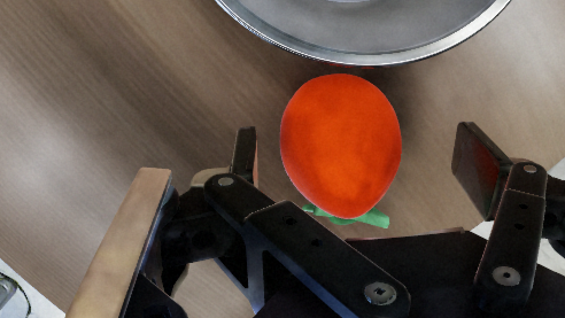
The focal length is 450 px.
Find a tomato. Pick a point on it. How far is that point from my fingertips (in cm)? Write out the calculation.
Where the fingertips would meet: pixel (356, 137), depth ≈ 17.4 cm
Tomato: pixel (326, 156), depth ≈ 15.1 cm
Forward = object depth - fingertip depth = 15.1 - 17.4 = -2.3 cm
Right of the fingertips ≈ -1.4 cm
Down from the fingertips ≈ 0.5 cm
Straight-line distance = √(forward² + right² + down²) = √((-2.3)² + (-1.4)² + 0.5²) = 2.7 cm
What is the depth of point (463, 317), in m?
0.073
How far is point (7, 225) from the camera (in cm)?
21.1
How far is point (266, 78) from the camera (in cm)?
18.5
